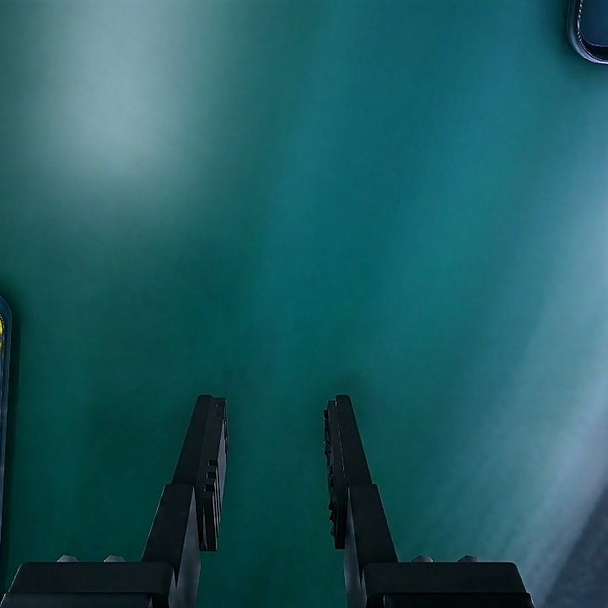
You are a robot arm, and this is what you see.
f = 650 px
vertical gripper jog to the surface at column 11, row 315 in wrist frame (meters; count down as positive) = -0.02
side offset from the fingertips to the surface at column 573, row 24 (meters; positive means left) = -0.07
the surface at column 11, row 315 left-right relation to gripper = left
